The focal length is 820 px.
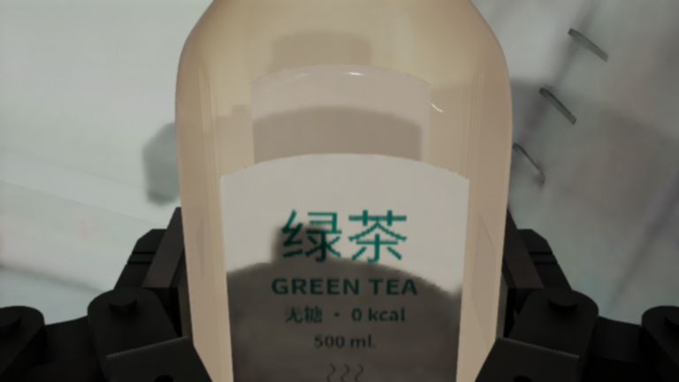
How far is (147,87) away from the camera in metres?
0.351

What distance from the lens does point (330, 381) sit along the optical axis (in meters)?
0.148

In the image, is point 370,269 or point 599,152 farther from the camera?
point 599,152

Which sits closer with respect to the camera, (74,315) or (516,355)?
(516,355)

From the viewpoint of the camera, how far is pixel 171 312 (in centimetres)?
14.8

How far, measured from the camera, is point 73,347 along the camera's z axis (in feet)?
0.448

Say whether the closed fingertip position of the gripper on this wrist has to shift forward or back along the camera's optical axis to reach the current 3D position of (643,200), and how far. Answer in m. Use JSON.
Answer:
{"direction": "forward", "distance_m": 0.097}

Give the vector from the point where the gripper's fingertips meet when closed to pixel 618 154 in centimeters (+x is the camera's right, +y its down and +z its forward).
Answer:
(10.2, -2.6, 11.7)

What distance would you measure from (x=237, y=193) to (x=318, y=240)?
1.6 cm

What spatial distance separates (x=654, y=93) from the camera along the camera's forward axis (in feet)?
0.947

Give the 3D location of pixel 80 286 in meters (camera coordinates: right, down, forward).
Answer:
(-0.124, 0.045, 0.389)

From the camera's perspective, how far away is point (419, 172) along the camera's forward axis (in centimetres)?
13.1

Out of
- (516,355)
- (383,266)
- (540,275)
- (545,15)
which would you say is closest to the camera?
(516,355)

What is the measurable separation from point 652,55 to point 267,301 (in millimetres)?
210

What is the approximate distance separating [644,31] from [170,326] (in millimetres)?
236

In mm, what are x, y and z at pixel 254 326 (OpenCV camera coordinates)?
(-15, 24, 143)

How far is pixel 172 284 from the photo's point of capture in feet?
0.484

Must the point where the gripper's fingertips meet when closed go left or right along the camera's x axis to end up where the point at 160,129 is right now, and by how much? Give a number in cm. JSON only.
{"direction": "left", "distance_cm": 8.0}

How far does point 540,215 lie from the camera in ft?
1.122

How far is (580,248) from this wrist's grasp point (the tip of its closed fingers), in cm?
15.5

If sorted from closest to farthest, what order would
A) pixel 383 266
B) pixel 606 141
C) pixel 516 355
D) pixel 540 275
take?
pixel 516 355 → pixel 383 266 → pixel 540 275 → pixel 606 141

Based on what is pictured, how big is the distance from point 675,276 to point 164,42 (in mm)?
218

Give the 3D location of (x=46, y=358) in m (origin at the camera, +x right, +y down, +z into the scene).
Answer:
(-0.048, 0.028, 0.134)

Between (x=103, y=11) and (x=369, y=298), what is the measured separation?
23.8cm

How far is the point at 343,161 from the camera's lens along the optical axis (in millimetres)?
130

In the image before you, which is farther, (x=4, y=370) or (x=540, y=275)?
(x=540, y=275)

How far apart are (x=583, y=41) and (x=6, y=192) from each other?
10.22 inches
